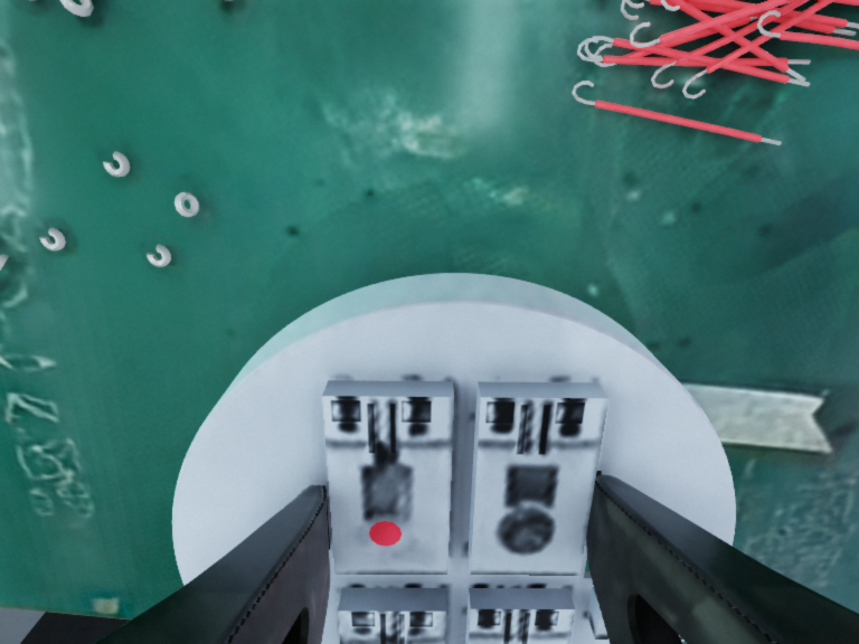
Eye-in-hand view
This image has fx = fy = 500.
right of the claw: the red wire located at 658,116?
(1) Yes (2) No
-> 1
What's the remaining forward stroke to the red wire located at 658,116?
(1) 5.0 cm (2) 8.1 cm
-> 1
